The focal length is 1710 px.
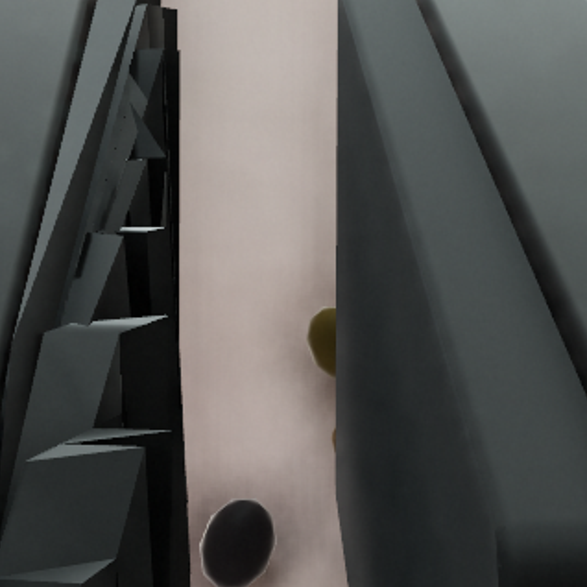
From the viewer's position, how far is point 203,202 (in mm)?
115

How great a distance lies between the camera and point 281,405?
11.1 centimetres

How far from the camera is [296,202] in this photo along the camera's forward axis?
0.12 meters

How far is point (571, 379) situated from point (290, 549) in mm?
69

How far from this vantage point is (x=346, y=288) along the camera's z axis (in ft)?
0.25

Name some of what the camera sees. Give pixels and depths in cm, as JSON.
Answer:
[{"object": "black bean", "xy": [227, 541], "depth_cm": 10.4}]

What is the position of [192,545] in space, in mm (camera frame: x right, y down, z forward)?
(-6, 16, 109)

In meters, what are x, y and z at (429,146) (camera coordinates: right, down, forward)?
(0.004, -0.005, 0.056)

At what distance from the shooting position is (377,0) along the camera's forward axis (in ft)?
0.24

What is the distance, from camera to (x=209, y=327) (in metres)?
0.11

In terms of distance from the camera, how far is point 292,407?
11.1 cm

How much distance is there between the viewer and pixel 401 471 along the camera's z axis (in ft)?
0.18
